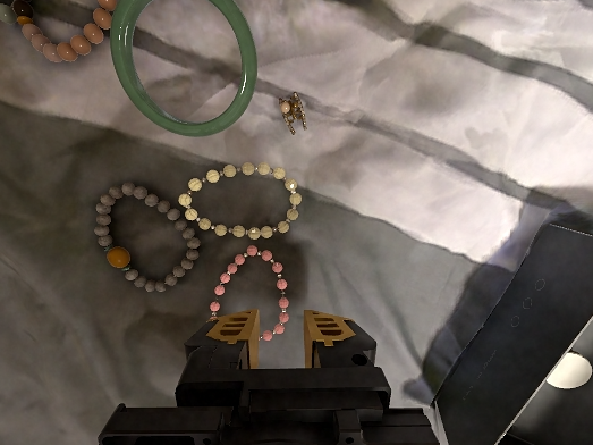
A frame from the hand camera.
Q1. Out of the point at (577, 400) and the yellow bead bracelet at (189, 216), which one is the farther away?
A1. The point at (577, 400) is farther.

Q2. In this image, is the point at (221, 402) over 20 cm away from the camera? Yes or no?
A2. No.

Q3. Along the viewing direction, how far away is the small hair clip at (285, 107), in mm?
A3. The depth is 164 mm.

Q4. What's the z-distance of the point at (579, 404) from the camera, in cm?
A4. It's roughly 22.7 cm from the lens.

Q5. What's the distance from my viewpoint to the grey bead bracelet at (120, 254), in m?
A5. Maybe 0.176 m.

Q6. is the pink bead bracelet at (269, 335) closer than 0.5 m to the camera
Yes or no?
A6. Yes.

